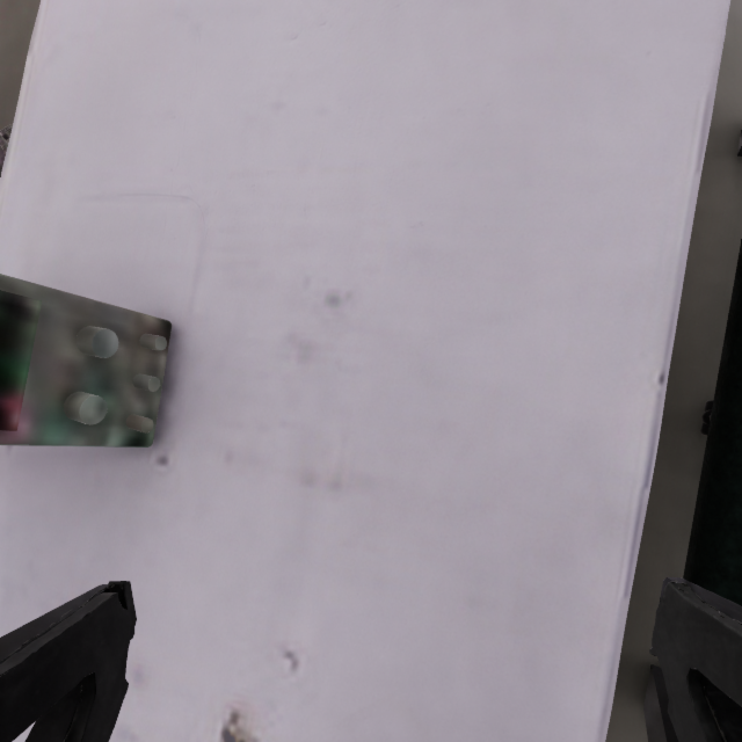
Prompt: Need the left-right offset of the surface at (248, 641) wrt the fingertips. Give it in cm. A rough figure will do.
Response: left by 7

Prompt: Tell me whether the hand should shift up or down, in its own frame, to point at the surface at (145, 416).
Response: down

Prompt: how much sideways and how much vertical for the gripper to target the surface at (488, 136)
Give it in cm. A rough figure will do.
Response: right by 5 / up by 9

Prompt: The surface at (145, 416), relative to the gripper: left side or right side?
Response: left

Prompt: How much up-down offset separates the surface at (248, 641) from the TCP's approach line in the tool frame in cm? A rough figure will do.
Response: down by 16

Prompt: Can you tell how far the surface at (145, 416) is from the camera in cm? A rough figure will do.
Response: 31

